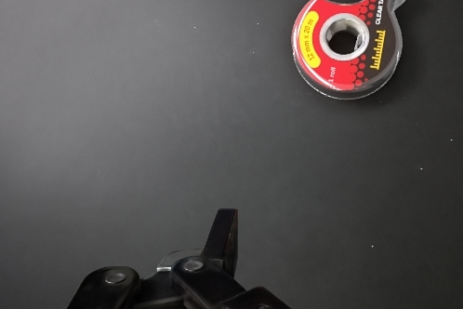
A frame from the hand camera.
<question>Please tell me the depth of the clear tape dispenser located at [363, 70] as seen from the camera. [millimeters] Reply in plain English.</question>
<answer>Close to 260 millimeters.</answer>
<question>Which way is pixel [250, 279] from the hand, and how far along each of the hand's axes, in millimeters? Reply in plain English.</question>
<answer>Estimate: 45 millimeters to the left, 78 millimeters down and 78 millimeters forward.</answer>
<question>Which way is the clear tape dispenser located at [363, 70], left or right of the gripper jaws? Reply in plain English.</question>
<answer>Right, as far as I can tell.</answer>
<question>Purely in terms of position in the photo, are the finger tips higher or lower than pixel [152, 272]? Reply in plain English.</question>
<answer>The finger tips are higher in the photo.</answer>
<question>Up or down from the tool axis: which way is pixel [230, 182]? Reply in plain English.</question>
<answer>For pointing at pixel [230, 182], the required vertical shift in the tool frame is down.</answer>
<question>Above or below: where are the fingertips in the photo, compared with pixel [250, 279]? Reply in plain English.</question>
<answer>The fingertips appear above pixel [250, 279] in the photo.</answer>
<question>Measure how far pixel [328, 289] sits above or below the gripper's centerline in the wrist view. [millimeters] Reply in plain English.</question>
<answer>Roughly 80 millimeters down.</answer>
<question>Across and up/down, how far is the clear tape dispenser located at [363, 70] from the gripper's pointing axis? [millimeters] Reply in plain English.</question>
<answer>To center the clear tape dispenser located at [363, 70] on the tool axis, the gripper moves 23 millimeters to the right and 48 millimeters up.</answer>
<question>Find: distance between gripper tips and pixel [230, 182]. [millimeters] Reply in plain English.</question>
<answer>I'd put it at 122 millimeters.</answer>
